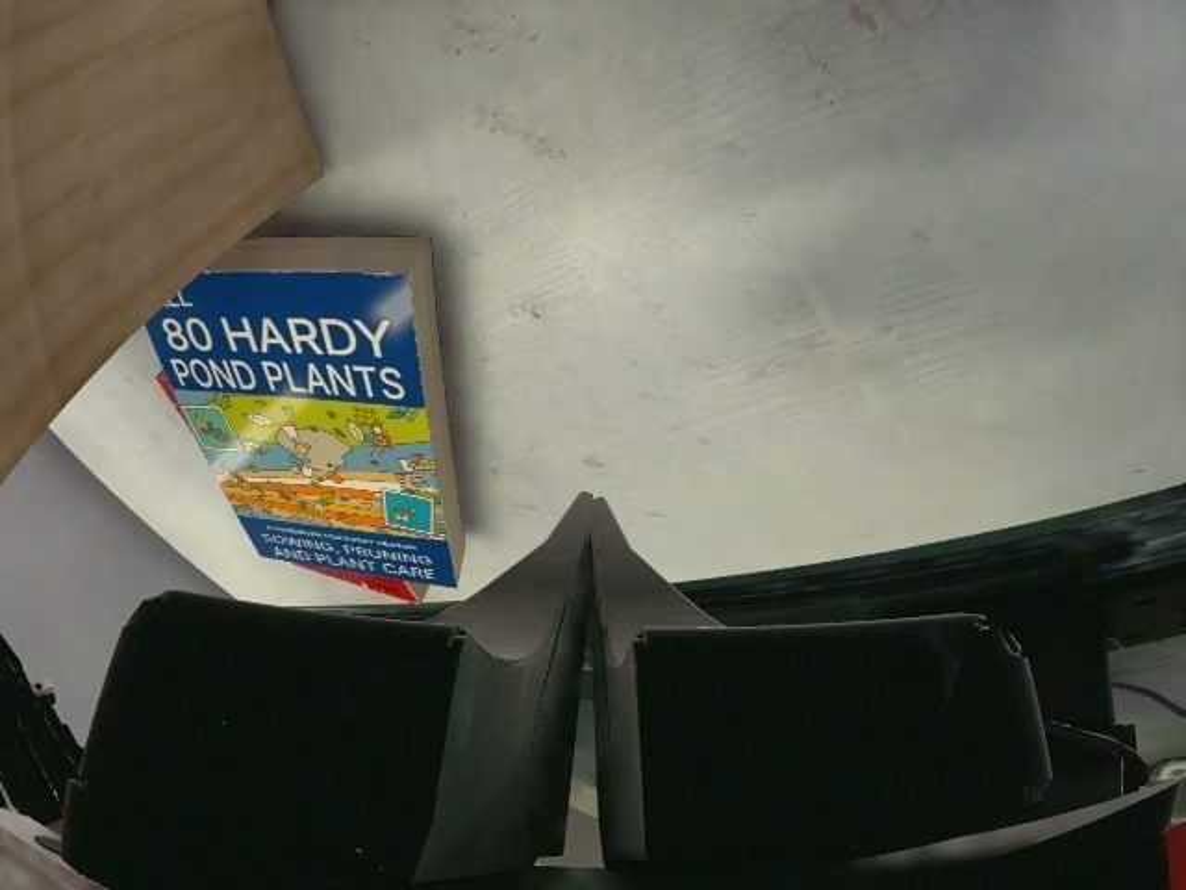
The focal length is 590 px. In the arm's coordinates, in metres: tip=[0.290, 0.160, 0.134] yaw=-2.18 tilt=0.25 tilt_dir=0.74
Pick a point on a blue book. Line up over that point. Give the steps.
Blue book: pixel (301, 419)
Where the gripper would land: (664, 283)
Offset right in the picture ≈ -0.144 m
Offset up in the picture ≈ -0.060 m
Picture right, in the arm's axes = (cos(yaw), sin(yaw)) = (cos(-2.18), sin(-2.18)) = (-0.572, -0.820)
Picture up, in the arm's axes = (-sin(yaw), cos(yaw)) = (0.820, -0.572)
Move = offset right · picture right + offset up · picture up = -0.144 · (-0.572, -0.820) + (-0.060) · (0.820, -0.572) = (0.033, 0.152) m
Goal = tip + move = (0.290, 0.160) + (0.033, 0.152) = (0.323, 0.312) m
Length of the move = √(0.033² + 0.152²) = 0.156 m
Lined up already (within 0.02 m)? 0.156 ≥ 0.02, so no
